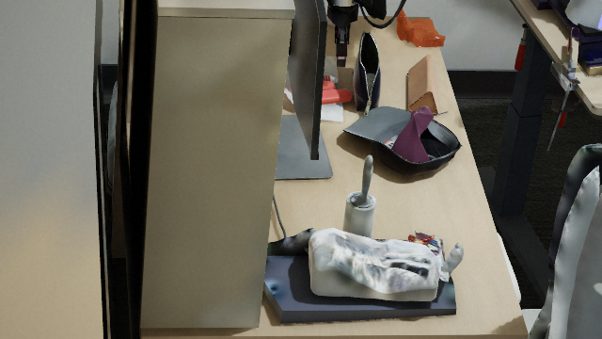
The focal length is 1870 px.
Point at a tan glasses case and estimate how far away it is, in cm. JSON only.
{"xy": [420, 94], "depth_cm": 445.2}
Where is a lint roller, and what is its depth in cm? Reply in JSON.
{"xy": [358, 203], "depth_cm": 398.0}
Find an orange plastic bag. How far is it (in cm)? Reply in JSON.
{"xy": [425, 32], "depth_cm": 472.8}
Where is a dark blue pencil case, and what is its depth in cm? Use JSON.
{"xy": [361, 92], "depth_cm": 441.9}
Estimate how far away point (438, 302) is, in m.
3.886
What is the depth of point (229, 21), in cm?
335.2
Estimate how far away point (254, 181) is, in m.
3.575
